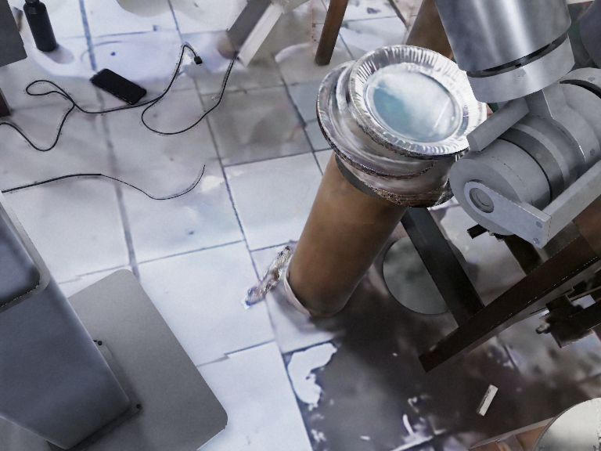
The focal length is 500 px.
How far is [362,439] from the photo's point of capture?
1218 mm

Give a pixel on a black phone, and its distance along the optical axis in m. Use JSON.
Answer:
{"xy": [128, 92], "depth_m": 1.628}

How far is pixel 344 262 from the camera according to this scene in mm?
1112

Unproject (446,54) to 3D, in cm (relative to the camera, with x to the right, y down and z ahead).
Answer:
(54.4, -63.7, 186.1)

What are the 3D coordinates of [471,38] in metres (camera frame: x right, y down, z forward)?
(0.121, -0.132, 0.353)

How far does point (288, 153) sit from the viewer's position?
1626 millimetres

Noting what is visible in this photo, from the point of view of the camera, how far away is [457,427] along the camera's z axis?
1271mm

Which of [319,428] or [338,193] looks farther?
[319,428]

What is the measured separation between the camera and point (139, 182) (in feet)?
4.842

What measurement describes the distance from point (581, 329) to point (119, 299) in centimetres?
105.5

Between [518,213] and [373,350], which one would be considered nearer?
[518,213]

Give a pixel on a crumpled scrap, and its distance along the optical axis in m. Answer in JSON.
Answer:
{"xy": [255, 296], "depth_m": 1.352}

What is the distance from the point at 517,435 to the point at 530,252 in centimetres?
38.8

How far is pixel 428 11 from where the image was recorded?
68.78 inches

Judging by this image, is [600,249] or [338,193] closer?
[600,249]

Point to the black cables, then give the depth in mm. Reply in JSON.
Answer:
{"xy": [198, 61], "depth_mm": 1747}

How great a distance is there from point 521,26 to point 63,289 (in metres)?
1.245

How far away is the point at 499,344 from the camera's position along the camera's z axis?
1.408 meters

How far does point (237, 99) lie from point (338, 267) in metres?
0.833

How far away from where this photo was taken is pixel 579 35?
2.885 feet
